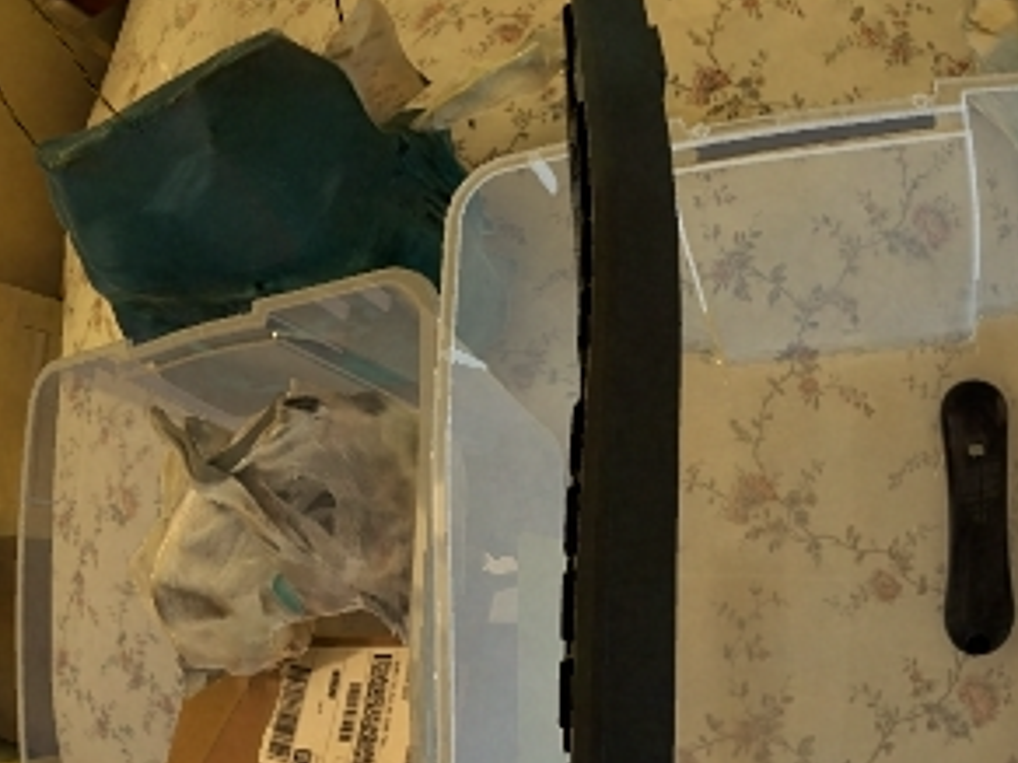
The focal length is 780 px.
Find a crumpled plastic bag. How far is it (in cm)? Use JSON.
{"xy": [341, 540], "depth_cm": 46.6}
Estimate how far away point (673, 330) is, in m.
0.171
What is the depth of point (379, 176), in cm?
45.3
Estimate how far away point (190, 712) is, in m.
0.562
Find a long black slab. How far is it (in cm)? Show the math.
Pixel: (606, 64)
Edge pixels: (580, 395), (681, 396)
Apparent size = sqrt((681 - 580)^2 + (396 - 395)^2) = 101 px
Actual size ≈ 2.2 cm
Depth = focal length * actual size / apparent size = 780 * 2.2 / 101 = 17.0 cm
